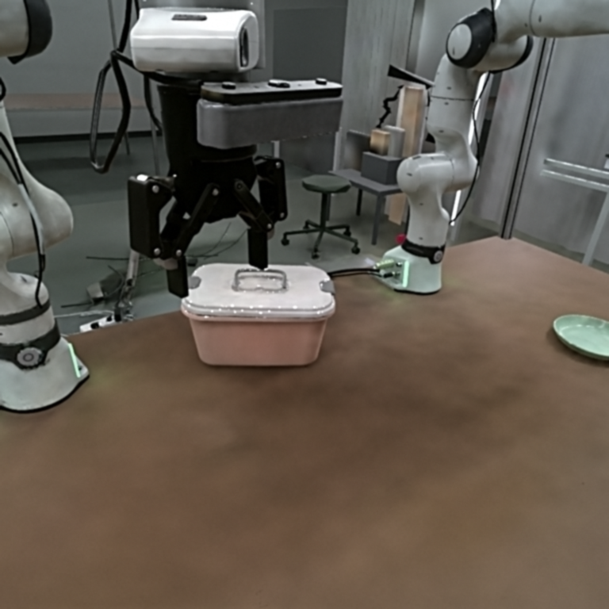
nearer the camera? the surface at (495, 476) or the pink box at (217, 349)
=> The surface at (495, 476)
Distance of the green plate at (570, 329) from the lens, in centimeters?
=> Roughly 126.5 centimeters
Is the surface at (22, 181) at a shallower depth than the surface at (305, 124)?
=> No
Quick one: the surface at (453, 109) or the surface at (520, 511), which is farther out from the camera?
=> The surface at (453, 109)
